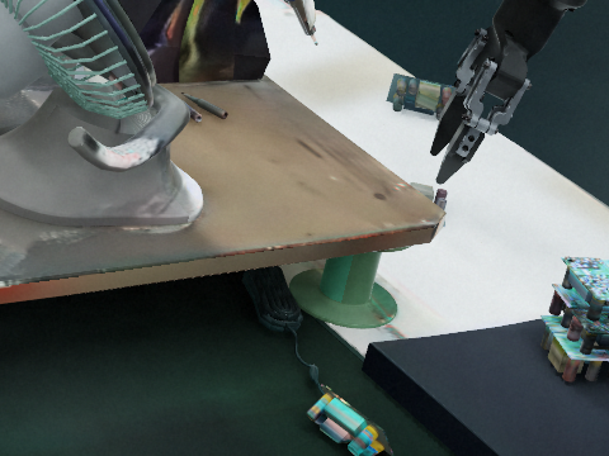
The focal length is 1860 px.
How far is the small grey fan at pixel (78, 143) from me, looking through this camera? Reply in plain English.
The camera is 1.19m from the small grey fan at pixel (78, 143).
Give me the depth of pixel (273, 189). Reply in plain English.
About 1.39m.
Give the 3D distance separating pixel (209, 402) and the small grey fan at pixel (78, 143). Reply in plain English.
Around 0.21m, point to point.
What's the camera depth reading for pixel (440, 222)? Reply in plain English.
The camera is 1.41m from pixel (440, 222).
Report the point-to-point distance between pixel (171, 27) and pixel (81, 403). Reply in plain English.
Roughly 0.39m.
